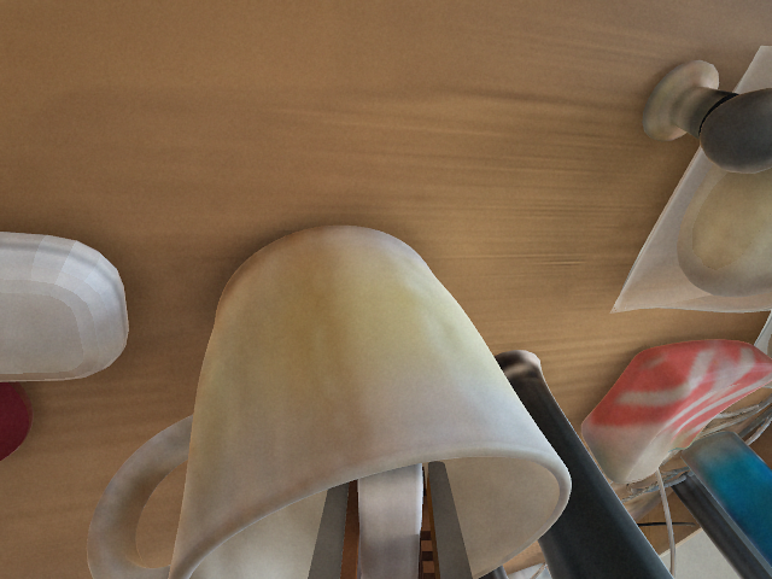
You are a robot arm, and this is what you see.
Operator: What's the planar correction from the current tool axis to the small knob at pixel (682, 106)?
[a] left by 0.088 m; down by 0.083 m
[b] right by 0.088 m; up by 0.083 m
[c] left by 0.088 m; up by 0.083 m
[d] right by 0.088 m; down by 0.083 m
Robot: b
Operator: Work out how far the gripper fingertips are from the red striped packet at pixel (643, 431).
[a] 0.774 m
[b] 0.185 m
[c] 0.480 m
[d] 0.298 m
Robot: b
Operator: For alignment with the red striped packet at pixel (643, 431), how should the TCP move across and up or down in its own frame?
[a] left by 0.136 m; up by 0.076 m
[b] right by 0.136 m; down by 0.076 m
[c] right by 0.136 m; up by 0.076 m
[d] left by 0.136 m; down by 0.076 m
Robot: b
